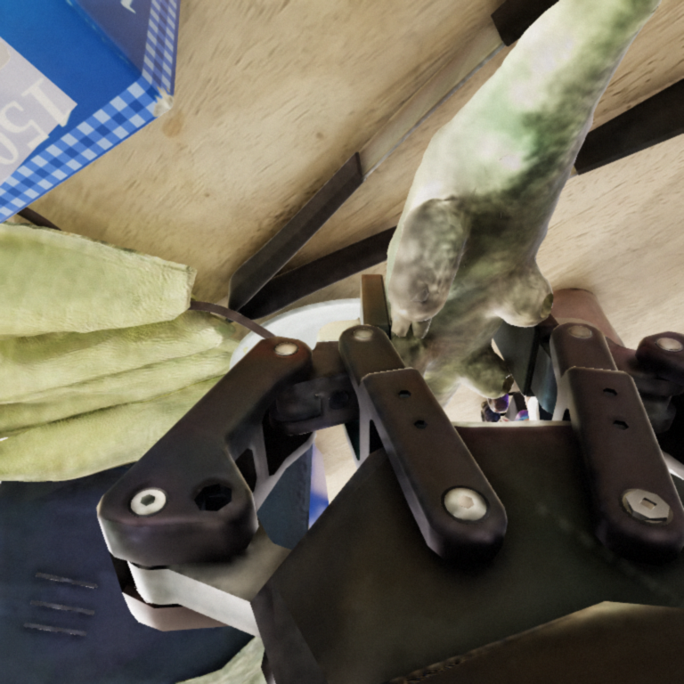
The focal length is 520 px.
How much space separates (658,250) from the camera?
0.34m

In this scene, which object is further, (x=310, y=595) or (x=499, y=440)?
(x=499, y=440)

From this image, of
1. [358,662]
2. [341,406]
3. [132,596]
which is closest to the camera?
[358,662]

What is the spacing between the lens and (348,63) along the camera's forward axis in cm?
21.4

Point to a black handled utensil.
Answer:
(248, 283)

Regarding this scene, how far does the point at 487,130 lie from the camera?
3.77 inches

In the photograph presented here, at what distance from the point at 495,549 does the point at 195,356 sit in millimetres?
312

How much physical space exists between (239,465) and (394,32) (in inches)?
7.12

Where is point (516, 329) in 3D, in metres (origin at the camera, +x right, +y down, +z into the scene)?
(0.049, -0.003, 0.146)

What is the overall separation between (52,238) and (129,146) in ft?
0.19

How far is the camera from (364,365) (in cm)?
11.2

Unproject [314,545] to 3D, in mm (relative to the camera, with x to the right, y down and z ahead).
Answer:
(-4, 30, 76)

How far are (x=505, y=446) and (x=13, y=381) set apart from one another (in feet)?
0.89

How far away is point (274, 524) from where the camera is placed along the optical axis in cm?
39.6

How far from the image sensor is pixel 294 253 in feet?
0.90

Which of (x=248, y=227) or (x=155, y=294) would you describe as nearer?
(x=155, y=294)

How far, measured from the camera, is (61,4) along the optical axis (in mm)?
115

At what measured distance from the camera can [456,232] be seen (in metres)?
0.11
